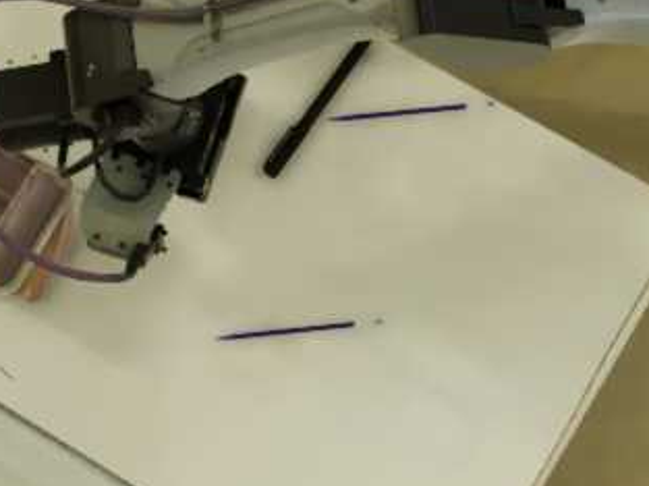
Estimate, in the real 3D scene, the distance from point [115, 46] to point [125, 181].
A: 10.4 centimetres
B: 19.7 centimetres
B
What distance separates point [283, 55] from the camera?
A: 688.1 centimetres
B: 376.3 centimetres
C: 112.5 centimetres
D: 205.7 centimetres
C
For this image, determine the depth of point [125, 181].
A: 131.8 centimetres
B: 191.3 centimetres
A
